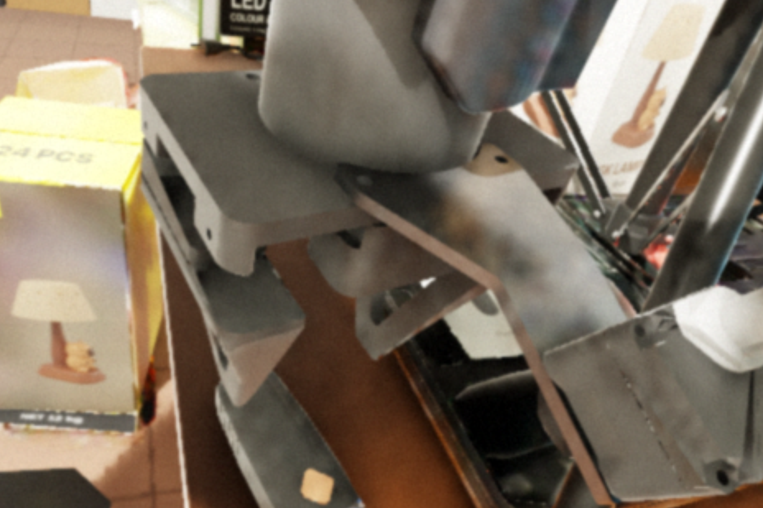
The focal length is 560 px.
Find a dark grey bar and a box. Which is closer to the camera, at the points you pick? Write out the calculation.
Dark grey bar: at (286, 469), depth: about 21.0 cm
Box: at (7, 206), depth: about 94.5 cm
Compare the depths: 21.0 < 94.5
Closer: dark grey bar
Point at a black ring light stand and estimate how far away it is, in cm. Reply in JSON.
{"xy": [689, 120], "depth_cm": 32.8}
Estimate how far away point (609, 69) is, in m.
0.42
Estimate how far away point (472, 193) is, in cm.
12.1
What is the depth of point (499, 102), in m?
0.11
